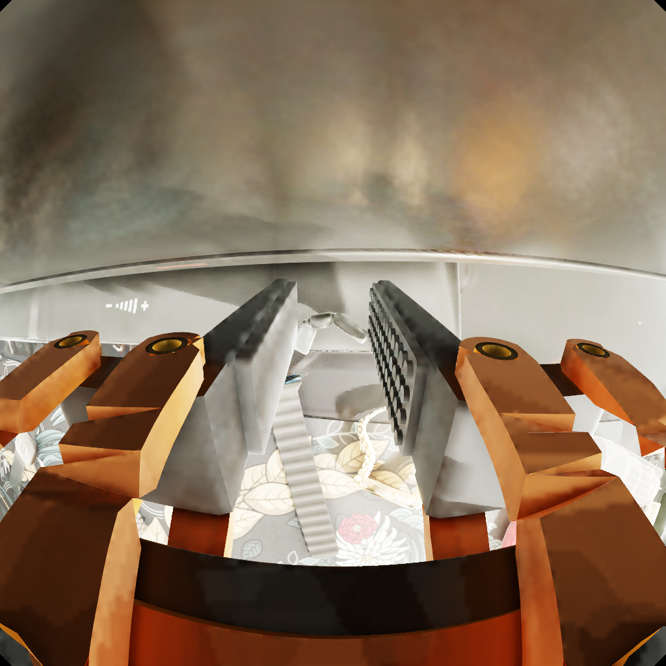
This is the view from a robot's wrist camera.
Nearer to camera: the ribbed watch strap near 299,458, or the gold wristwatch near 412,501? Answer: the gold wristwatch
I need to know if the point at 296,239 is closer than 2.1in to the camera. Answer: no
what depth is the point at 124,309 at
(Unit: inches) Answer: ~5.3in
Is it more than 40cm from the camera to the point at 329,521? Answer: no
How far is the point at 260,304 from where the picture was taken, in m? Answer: ~0.074m
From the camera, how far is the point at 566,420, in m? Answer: ~0.024m
